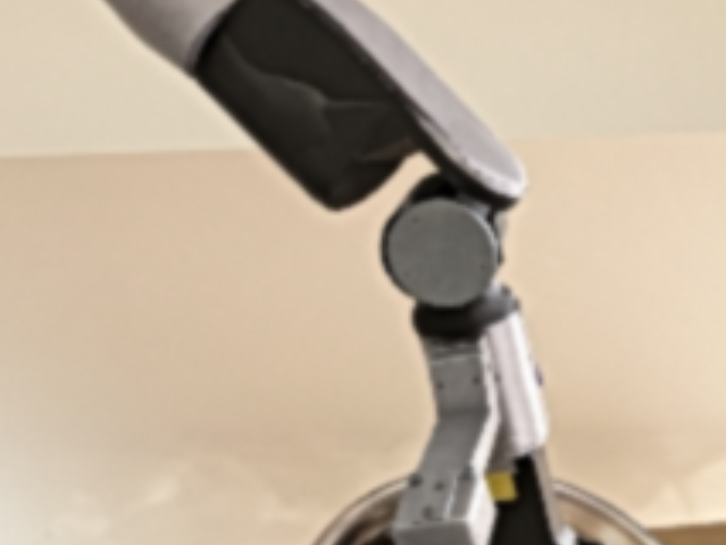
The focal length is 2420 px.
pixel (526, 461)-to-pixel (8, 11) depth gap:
178 centimeters
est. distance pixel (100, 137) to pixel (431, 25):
50 centimeters
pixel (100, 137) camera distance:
297 centimeters
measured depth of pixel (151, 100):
303 centimeters
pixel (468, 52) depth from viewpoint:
318 centimeters
